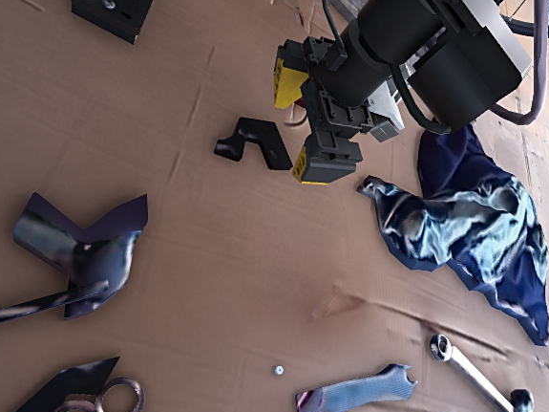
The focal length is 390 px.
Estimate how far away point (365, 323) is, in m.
0.467
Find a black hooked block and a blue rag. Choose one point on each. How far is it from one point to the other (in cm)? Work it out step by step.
Black hooked block: at (280, 161), depth ≈ 46.6 cm
Blue rag: at (475, 194), depth ≈ 60.8 cm
Gap across the image ≈ 30.8 cm
Depth gap = 60.8 - 46.6 = 14.2 cm
Total distance = √(gap across the image² + depth gap²) = √(30.8² + 14.2²) = 33.9 cm
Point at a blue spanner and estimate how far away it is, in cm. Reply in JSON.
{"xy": [335, 399], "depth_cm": 40.7}
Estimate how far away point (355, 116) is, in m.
0.372
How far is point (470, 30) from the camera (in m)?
0.269
